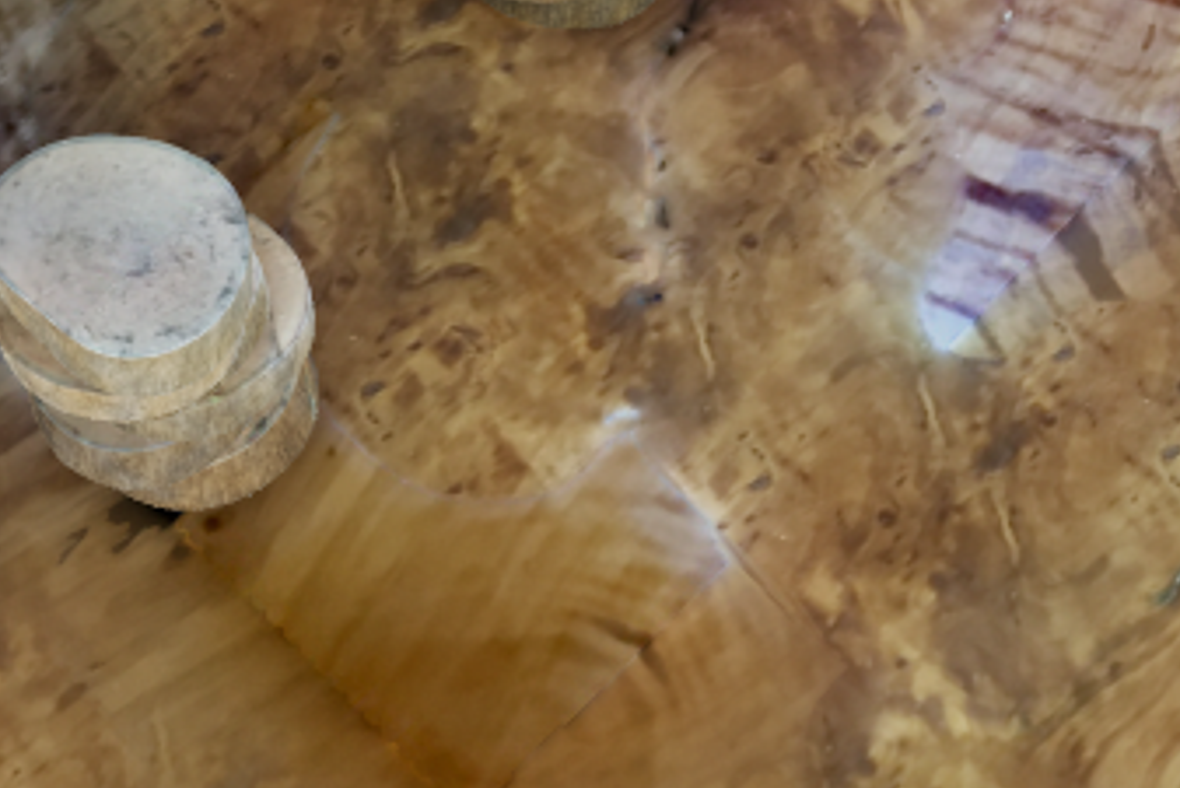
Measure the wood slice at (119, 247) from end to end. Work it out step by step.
Actual span ~ 7.8 cm
Opposite edges: (26, 154), (227, 355)
Span in pixels = sqrt((227 - 26)**2 + (355 - 154)**2) = 284 px
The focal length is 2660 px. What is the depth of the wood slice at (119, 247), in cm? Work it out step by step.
Depth = focal length * actual span / span in pixels = 2660 * 7.8 / 284 = 73.1 cm
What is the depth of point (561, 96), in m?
0.89
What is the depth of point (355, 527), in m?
0.81
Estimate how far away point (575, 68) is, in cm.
89.0
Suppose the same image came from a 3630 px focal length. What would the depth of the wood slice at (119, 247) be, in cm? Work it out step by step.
Depth = focal length * actual span / span in pixels = 3630 * 7.8 / 284 = 99.7 cm
